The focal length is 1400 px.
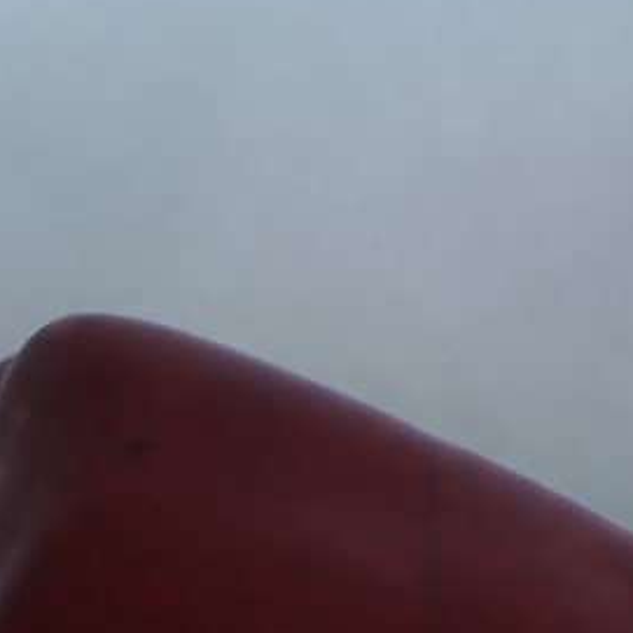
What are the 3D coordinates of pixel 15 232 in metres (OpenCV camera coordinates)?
(-0.061, -0.017, 0.291)

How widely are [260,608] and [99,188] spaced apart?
0.644ft

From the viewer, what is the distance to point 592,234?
0.283 meters

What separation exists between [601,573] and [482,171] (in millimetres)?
165

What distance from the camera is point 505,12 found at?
0.991 feet

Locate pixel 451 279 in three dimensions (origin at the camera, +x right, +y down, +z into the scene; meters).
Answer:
(0.027, -0.007, 0.282)

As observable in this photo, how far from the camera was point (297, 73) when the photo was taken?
0.300 metres

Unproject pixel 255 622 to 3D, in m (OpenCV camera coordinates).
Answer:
(-0.005, 0.023, 0.106)

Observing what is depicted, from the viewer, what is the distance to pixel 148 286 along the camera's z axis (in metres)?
0.285

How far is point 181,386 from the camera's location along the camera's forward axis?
0.458 ft

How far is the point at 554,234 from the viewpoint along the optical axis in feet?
0.931

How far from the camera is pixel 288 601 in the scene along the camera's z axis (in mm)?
109

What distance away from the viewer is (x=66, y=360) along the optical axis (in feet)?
0.484

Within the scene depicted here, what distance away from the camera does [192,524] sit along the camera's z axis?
0.382 feet
